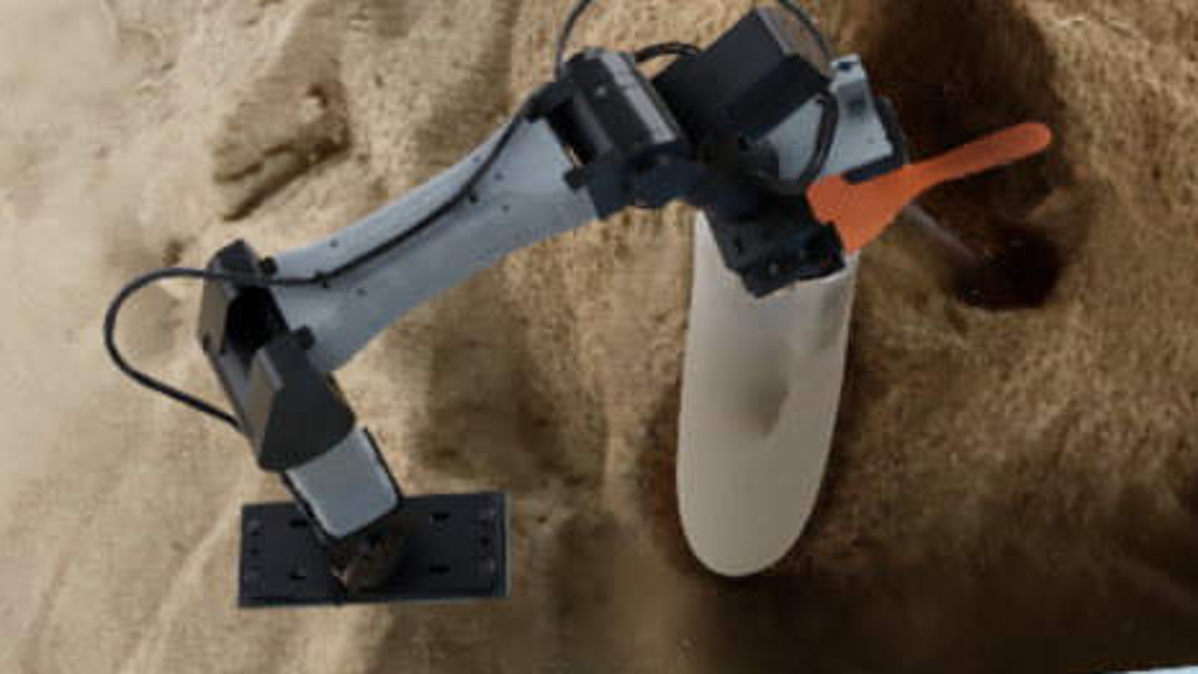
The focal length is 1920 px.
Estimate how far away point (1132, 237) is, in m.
1.46
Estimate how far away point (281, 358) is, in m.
1.04
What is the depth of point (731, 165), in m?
1.14
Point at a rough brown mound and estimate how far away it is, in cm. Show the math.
Pixel: (1096, 219)
Opposite edges: (1021, 235), (1133, 199)
Span in pixels = sqrt((1133 - 1021)^2 + (235 - 199)^2) = 118 px
True span ≈ 8.7 cm
Depth = focal length * true span / span in pixels = 1920 * 8.7 / 118 = 141.6 cm
